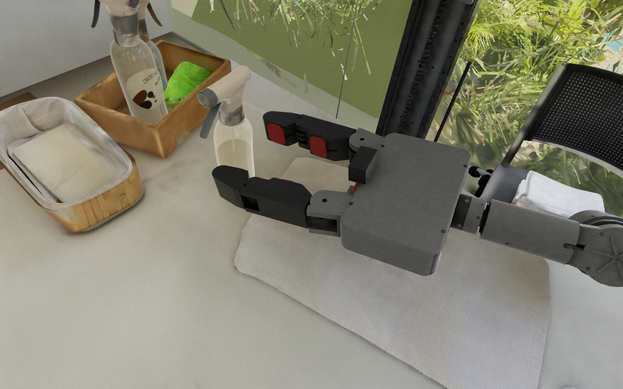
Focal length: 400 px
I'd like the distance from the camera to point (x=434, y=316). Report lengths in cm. 51.4
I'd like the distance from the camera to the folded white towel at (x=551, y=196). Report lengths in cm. 121.5
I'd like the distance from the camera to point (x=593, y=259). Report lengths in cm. 41.0
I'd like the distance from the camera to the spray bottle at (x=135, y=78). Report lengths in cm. 58.6
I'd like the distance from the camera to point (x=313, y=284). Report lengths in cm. 52.8
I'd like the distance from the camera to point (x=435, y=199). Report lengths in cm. 45.1
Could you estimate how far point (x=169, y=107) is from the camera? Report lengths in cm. 70.1
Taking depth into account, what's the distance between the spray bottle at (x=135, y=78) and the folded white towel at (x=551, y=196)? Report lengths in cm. 119.4
